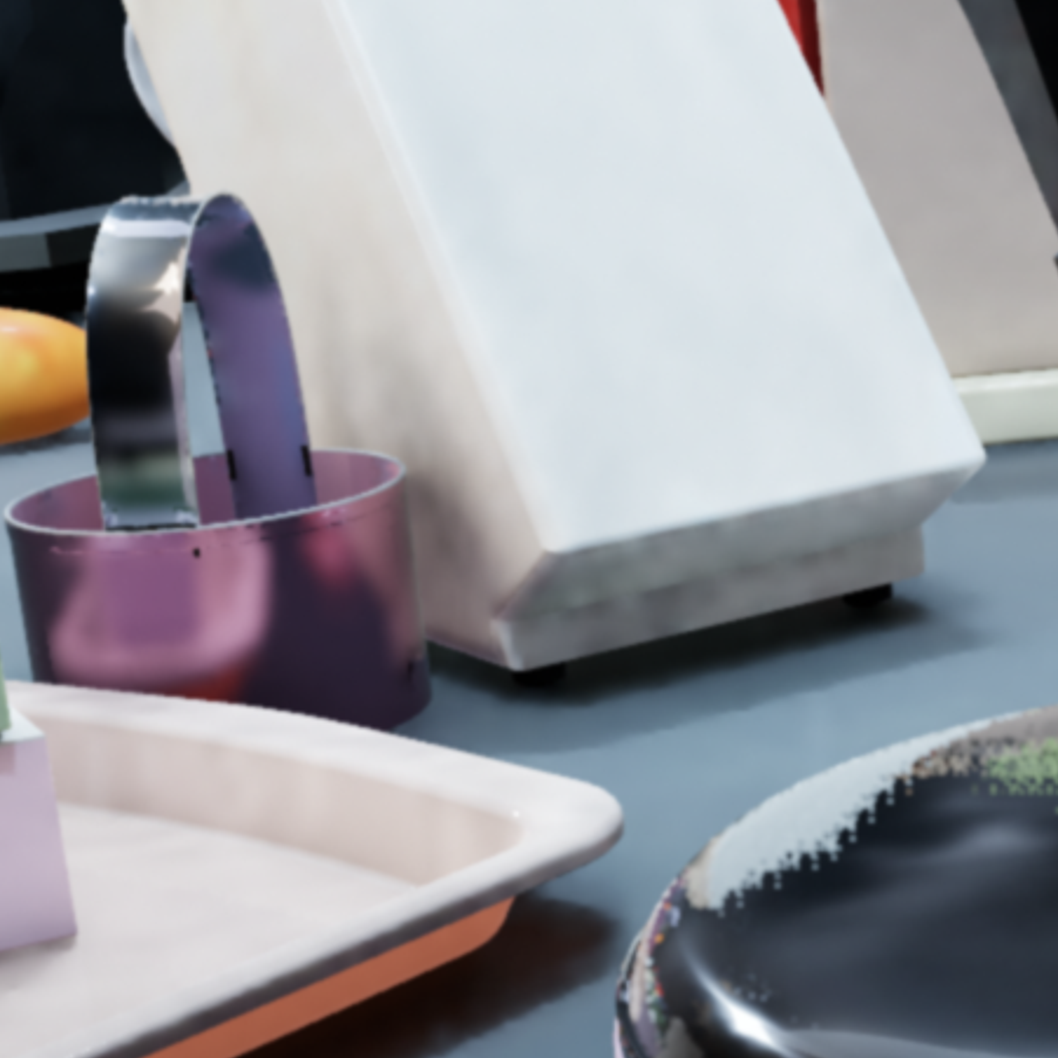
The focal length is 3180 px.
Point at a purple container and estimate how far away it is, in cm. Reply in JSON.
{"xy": [266, 536], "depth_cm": 41.9}
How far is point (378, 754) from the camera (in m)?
0.378
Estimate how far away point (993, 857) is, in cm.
22.0
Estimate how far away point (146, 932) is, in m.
0.356
